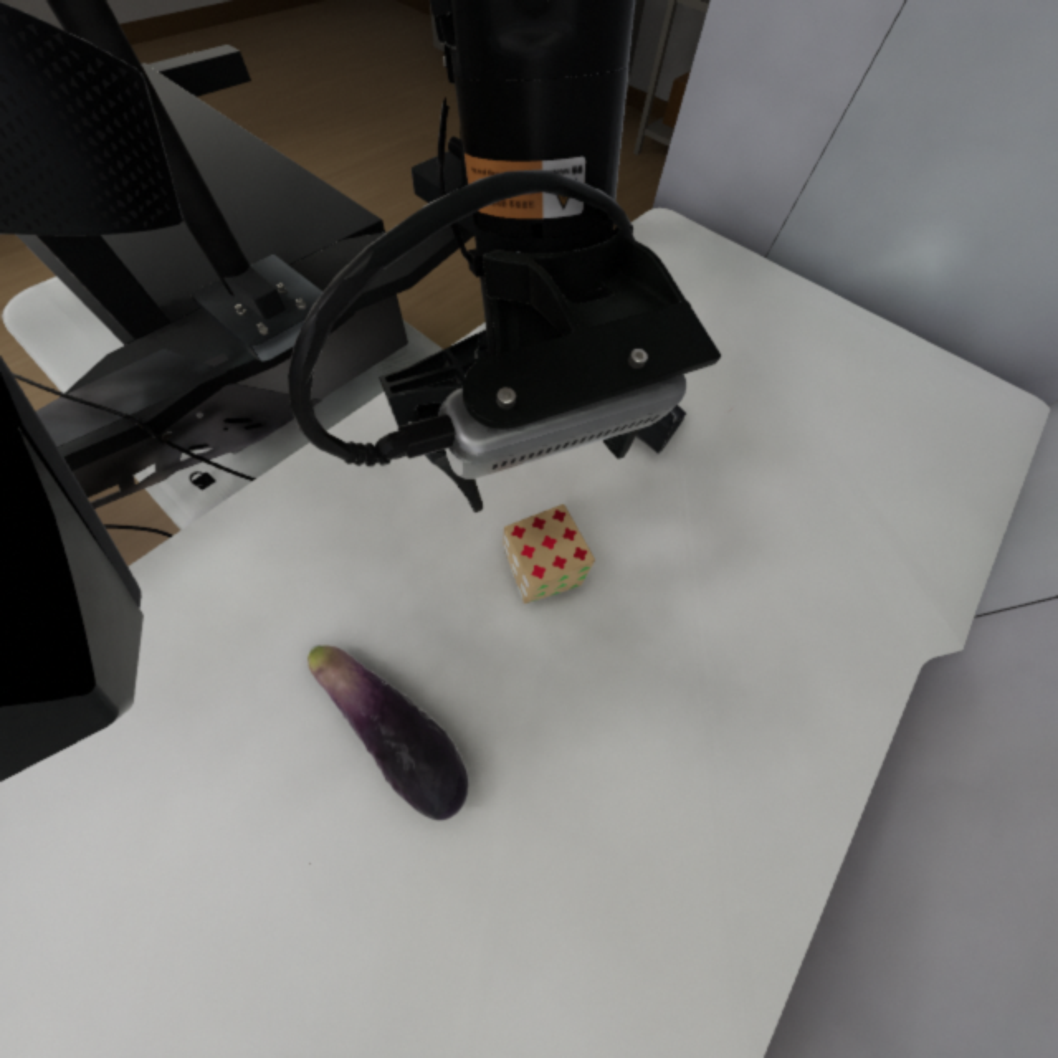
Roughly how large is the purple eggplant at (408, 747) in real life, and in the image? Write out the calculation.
Real span: about 15.2 cm
Endpoints: (323, 644), (460, 809)
Span in pixels = sqrt((460 - 323)^2 + (809 - 644)^2) = 214 px
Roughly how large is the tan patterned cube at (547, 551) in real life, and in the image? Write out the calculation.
Real span: about 7.2 cm
Endpoints: (534, 514), (563, 591)
Span in pixels = sqrt((563 - 534)^2 + (591 - 514)^2) = 82 px
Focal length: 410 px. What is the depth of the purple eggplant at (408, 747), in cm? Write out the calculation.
Distance from the camera = focal length * real span / span in pixels = 410 * 15.2 / 214 = 29.1 cm
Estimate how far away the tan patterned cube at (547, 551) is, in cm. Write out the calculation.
Distance from the camera = focal length * real span / span in pixels = 410 * 7.2 / 82 = 36.0 cm
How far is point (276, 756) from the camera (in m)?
0.30
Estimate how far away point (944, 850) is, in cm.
27.5
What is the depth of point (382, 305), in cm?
63.1
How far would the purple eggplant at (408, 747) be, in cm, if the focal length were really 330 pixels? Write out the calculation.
Distance from the camera = focal length * real span / span in pixels = 330 * 15.2 / 214 = 23.4 cm
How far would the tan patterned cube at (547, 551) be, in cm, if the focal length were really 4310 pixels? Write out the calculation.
Distance from the camera = focal length * real span / span in pixels = 4310 * 7.2 / 82 = 378.4 cm
